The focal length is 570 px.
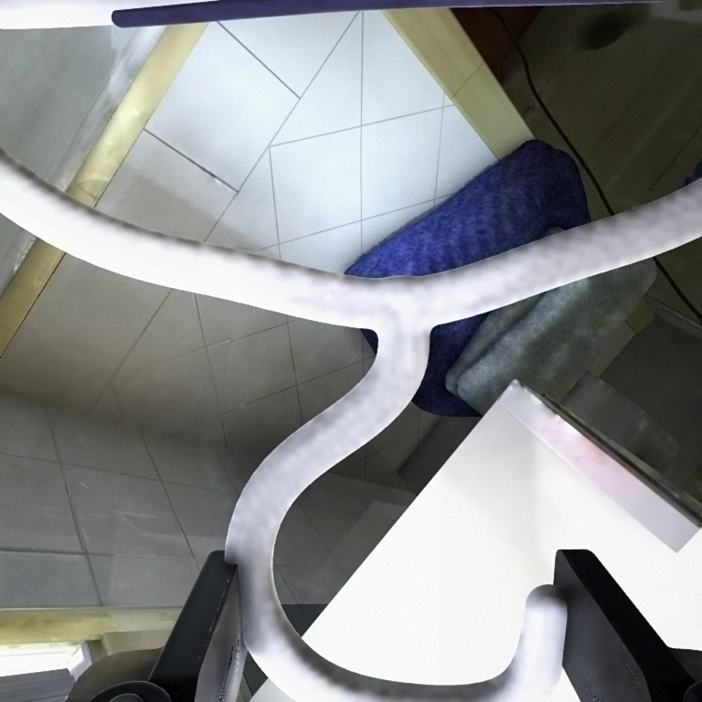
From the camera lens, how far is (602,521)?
30.9cm

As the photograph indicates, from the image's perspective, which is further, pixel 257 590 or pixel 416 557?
pixel 416 557

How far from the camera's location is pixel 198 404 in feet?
2.293

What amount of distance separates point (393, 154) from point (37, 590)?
0.535m

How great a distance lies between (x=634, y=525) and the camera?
0.982 ft

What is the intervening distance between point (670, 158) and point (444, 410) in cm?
100.4

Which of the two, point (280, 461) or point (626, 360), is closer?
point (280, 461)

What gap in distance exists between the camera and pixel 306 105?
1.851 feet

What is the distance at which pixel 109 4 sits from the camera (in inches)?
3.53

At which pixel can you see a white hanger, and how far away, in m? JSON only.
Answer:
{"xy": [95, 235], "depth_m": 0.096}

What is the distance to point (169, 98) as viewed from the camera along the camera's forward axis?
0.495 metres

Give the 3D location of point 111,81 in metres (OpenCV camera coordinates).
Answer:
(-0.205, -0.230, 0.489)

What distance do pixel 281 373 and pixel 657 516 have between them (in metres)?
0.517

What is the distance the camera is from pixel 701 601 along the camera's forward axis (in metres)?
0.271

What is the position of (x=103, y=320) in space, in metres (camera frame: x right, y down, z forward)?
(-0.248, -0.031, 0.575)

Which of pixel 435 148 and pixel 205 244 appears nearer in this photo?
pixel 205 244

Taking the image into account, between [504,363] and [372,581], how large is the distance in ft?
1.297

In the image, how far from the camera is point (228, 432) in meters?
0.751
